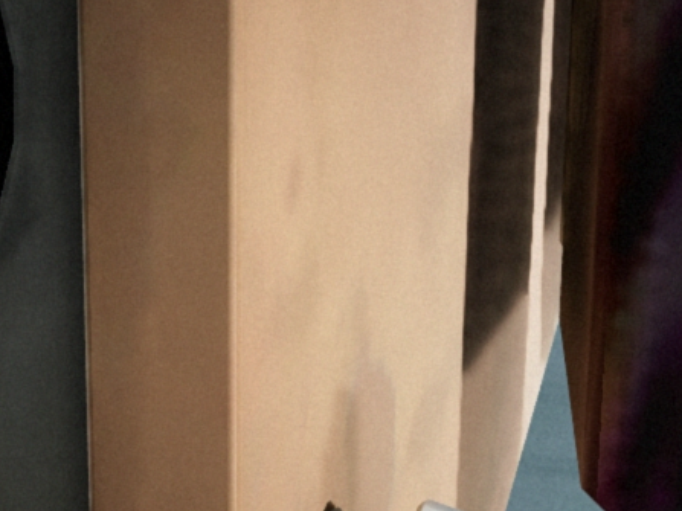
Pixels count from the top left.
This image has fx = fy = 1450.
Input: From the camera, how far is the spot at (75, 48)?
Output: As far as I can tell, the spot at (75, 48) is 7.5 cm from the camera.
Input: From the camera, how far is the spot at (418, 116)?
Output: As far as I can tell, the spot at (418, 116) is 10.7 cm from the camera.
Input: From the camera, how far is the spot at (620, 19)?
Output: As far as I can tell, the spot at (620, 19) is 13.3 cm from the camera.
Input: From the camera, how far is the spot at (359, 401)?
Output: As far as I can tell, the spot at (359, 401) is 8.9 cm from the camera.
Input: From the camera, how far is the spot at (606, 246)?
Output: As far as I can tell, the spot at (606, 246) is 13.7 cm from the camera.
